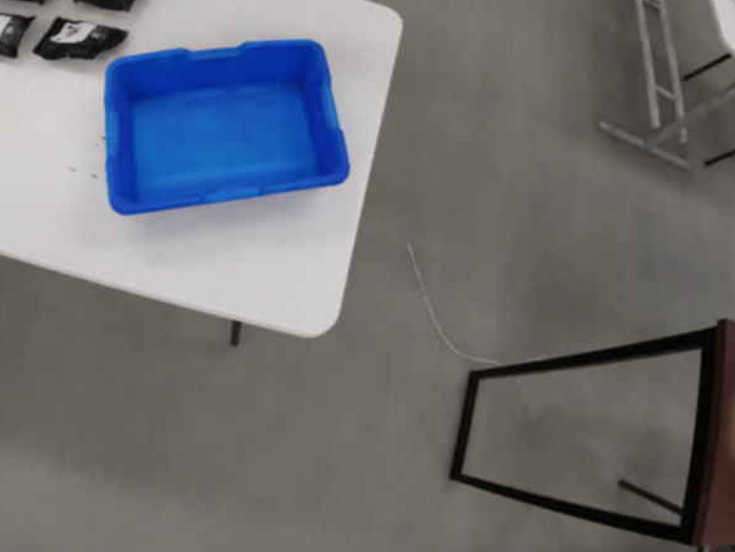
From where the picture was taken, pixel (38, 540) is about 113 centimetres away.
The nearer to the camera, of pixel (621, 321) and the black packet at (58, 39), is the black packet at (58, 39).
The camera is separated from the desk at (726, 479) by 59 centimetres.
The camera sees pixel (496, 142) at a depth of 176 centimetres.
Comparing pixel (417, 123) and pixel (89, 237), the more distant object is pixel (417, 123).
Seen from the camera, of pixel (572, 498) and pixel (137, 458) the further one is pixel (572, 498).
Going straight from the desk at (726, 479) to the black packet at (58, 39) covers 120 centimetres.
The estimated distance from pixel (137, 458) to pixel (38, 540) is 40 centimetres.
